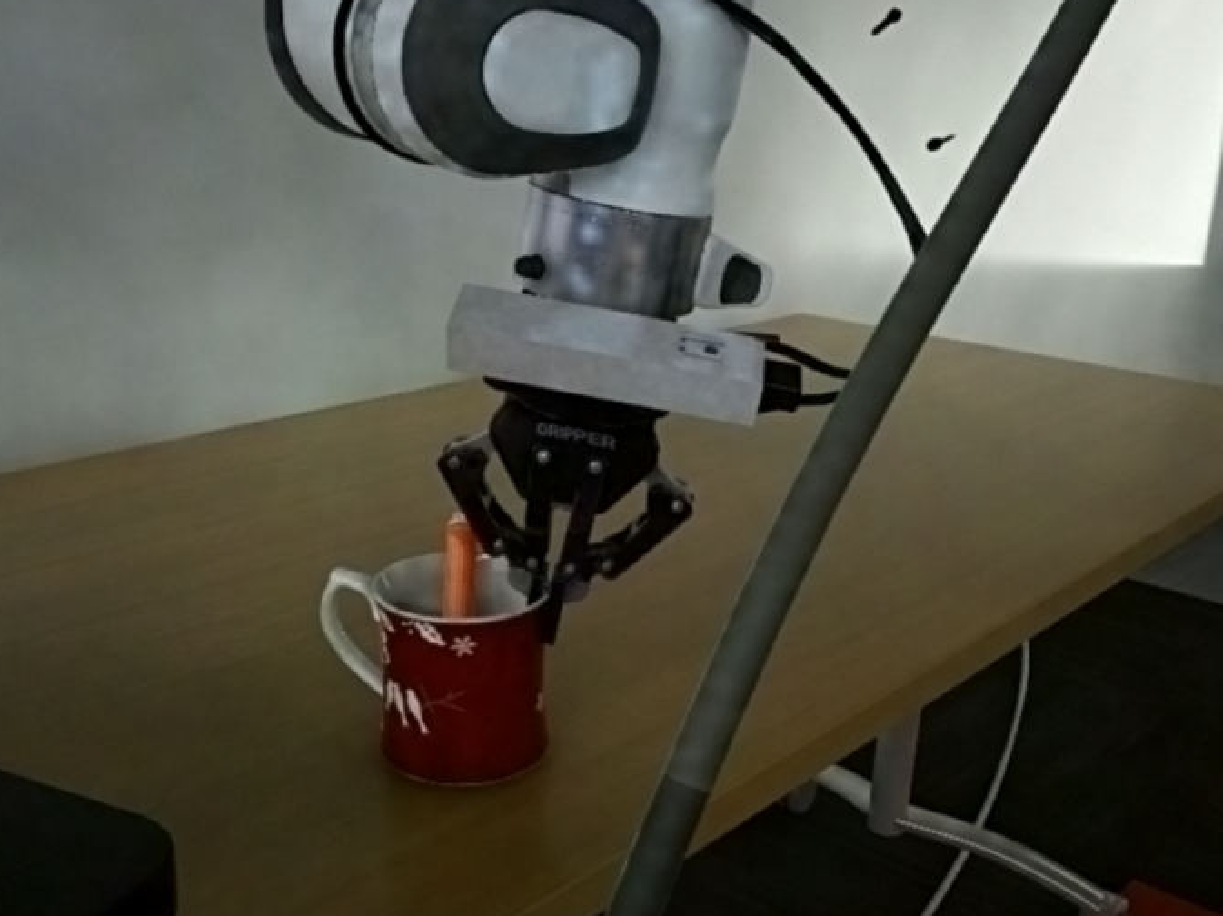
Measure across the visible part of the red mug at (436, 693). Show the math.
Real span ≈ 12.6 cm
Opposite edges: (436, 552), (436, 783)
Span in the image = 783 − 552 = 231 px
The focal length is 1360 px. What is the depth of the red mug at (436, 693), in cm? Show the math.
Distance = focal length × real span ÷ span in the image = 1360 × 12.6 ÷ 231 = 74.2 cm
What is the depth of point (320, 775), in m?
0.699
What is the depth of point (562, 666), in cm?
83.3
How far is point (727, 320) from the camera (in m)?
1.914
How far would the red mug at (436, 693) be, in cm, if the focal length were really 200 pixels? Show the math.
Distance = focal length × real span ÷ span in the image = 200 × 12.6 ÷ 231 = 10.9 cm
